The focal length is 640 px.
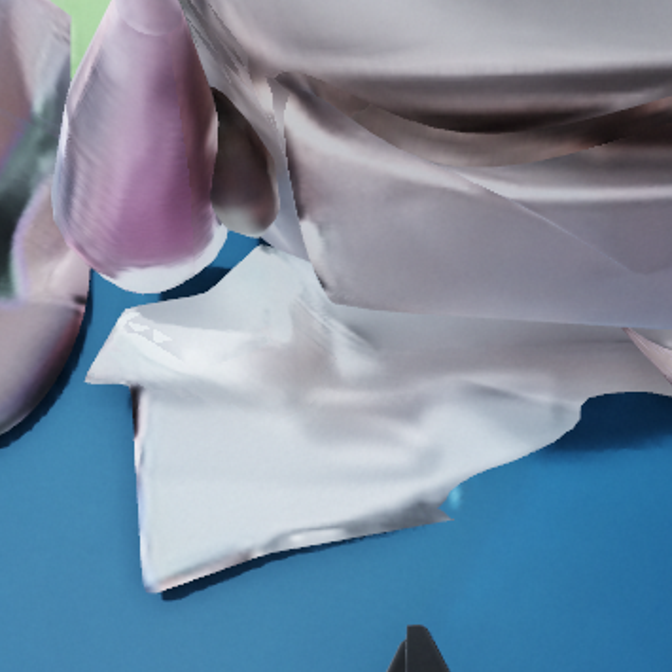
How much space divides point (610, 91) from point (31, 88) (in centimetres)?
21.9

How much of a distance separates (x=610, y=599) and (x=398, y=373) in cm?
8.3

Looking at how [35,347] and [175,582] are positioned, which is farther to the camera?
[35,347]

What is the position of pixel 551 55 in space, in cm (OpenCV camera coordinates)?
(3.4, -4.3, 10.0)

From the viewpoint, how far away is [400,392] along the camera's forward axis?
0.18m

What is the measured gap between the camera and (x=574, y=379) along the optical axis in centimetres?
18.3

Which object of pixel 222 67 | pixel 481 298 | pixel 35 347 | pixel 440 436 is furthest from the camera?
pixel 35 347

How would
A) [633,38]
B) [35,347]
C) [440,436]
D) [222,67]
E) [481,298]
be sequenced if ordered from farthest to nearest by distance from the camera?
1. [35,347]
2. [440,436]
3. [481,298]
4. [222,67]
5. [633,38]

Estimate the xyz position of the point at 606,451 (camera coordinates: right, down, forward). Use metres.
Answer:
(0.076, 0.032, 0.171)

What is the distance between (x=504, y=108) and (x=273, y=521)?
0.378ft

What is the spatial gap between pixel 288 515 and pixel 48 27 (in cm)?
19.0

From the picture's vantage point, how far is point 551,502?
0.17 meters

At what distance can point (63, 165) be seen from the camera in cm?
14.5

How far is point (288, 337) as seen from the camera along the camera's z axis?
172mm

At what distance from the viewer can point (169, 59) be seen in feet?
0.37

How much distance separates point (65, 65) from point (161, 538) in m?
0.17

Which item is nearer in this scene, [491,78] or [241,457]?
[491,78]

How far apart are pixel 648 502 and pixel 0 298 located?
8.37 inches

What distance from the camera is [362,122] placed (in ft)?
0.33

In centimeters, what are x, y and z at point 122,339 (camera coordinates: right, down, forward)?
(-5.9, 0.2, 18.6)

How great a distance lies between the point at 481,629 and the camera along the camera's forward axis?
15.1 centimetres

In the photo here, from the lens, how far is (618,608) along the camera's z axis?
0.15 m

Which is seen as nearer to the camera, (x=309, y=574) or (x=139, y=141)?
(x=139, y=141)
